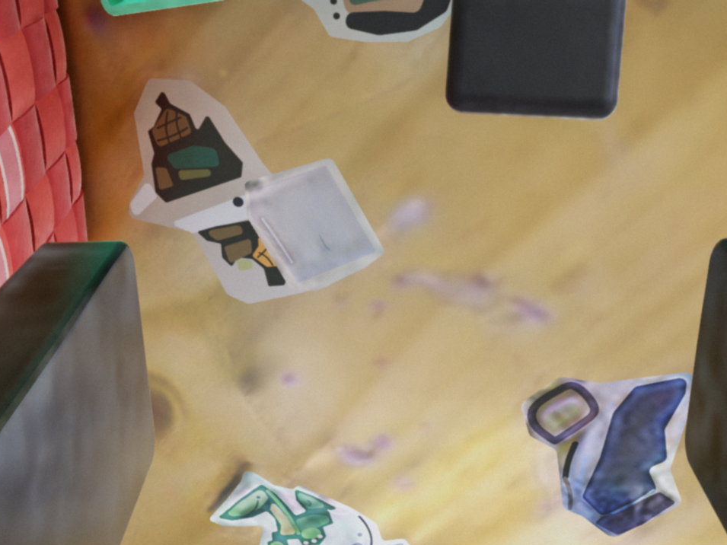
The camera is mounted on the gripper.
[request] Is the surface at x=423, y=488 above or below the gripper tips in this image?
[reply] Below
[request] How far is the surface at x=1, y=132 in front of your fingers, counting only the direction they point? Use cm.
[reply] 10.7 centimetres
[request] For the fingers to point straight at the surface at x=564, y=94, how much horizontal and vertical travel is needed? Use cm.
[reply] Right by 2.6 centimetres / up by 0.8 centimetres
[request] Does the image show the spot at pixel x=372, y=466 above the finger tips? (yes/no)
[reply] No
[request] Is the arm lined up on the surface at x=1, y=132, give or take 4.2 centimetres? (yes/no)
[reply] No
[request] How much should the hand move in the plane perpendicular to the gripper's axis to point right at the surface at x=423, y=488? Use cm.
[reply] Right by 1.1 centimetres / down by 14.0 centimetres
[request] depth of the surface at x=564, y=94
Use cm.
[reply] 14.3 centimetres
